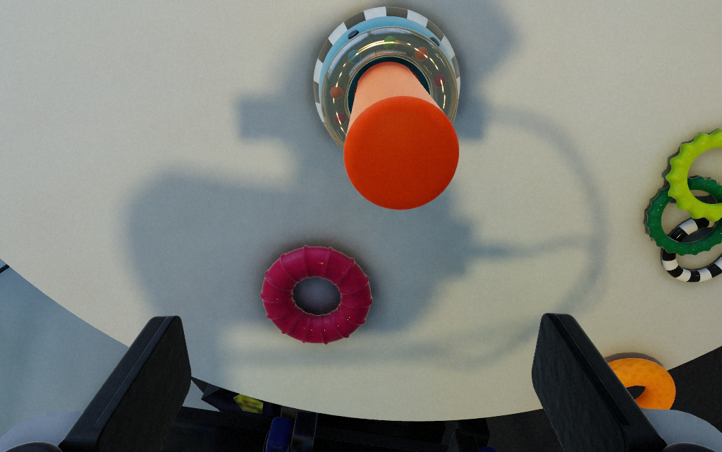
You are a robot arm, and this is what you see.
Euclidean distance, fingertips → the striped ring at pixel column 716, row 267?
~391 millimeters
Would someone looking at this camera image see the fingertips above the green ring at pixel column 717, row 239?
no
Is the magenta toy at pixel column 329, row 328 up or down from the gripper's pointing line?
down
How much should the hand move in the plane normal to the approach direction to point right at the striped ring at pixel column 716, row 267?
296 millimeters to the right and 112 millimeters down
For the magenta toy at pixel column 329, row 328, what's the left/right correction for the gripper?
27 millimeters to the left
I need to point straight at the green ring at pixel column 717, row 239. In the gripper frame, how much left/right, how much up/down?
278 millimeters to the right and 80 millimeters down
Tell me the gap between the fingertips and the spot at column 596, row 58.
~296 millimeters
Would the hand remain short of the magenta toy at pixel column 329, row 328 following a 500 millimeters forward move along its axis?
no
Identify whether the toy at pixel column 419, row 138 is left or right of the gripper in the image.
right
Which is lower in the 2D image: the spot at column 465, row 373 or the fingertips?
the spot at column 465, row 373
